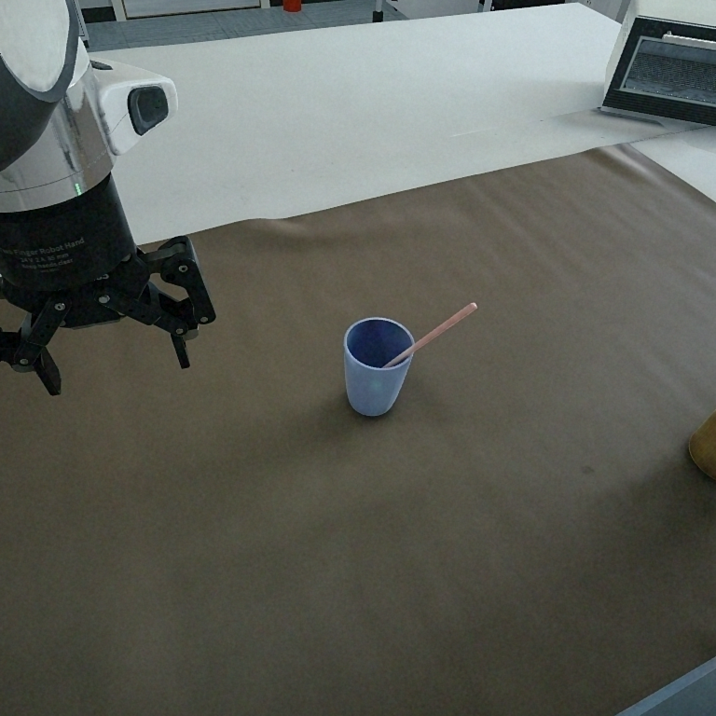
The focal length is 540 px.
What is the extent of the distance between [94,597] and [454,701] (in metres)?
0.344

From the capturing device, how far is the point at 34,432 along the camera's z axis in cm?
63.0

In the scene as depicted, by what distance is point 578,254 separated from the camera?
89.2cm

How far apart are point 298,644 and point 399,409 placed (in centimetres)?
28.5

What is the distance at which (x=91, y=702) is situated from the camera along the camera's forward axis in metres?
0.461

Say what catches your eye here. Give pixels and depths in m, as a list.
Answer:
- blue cup [378,351]: 0.661 m
- pink chopstick [430,336]: 0.556 m

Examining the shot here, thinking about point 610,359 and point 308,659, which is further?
point 610,359

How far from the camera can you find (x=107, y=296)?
334 mm

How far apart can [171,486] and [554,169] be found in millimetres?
912

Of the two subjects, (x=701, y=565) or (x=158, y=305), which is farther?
(x=701, y=565)

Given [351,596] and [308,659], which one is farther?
[351,596]

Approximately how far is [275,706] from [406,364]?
0.340m

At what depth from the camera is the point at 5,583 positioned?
1.707 feet

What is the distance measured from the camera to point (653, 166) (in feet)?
3.590

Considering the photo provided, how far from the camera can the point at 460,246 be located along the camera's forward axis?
0.893 meters

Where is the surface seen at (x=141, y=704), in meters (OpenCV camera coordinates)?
(-0.184, 0.294, 0.461)

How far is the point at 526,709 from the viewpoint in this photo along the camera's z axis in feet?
1.548

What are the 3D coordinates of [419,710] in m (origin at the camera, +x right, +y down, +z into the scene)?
(0.052, 0.303, 0.467)
